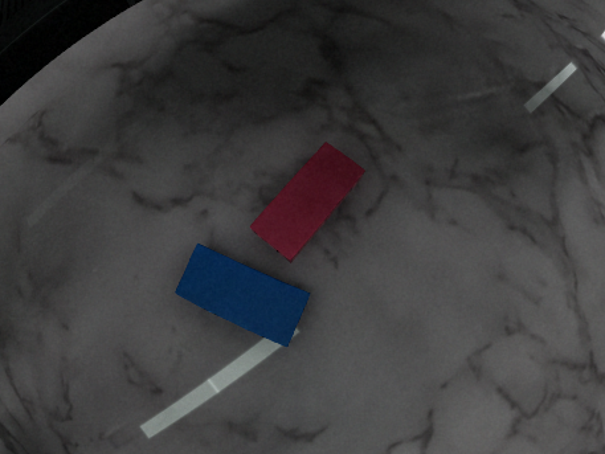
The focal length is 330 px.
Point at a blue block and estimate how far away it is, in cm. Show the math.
Pixel: (265, 303)
Opposite edges: (185, 269), (299, 320)
Size in the image = sqrt((299 - 185)^2 + (320 - 269)^2) = 125 px
Actual size ≈ 4.3 cm
Depth = focal length * actual size / size in the image = 330 * 4.3 / 125 = 11.4 cm
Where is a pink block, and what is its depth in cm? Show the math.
Pixel: (298, 205)
Opposite edges: (270, 245), (345, 155)
Size in the image = sqrt((345 - 270)^2 + (245 - 155)^2) = 117 px
Actual size ≈ 4.3 cm
Depth = focal length * actual size / size in the image = 330 * 4.3 / 117 = 12.1 cm
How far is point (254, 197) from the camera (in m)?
0.124
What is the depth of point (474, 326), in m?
0.109
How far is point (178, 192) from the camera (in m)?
0.125
